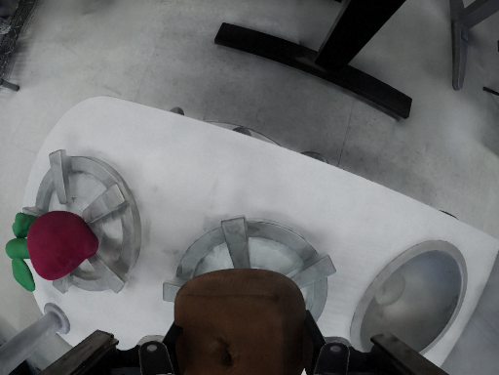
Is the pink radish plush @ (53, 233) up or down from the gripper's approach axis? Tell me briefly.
It's up.
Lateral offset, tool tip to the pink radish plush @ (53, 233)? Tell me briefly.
Just about 152 millimeters left.
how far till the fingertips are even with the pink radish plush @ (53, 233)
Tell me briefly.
21 millimeters.
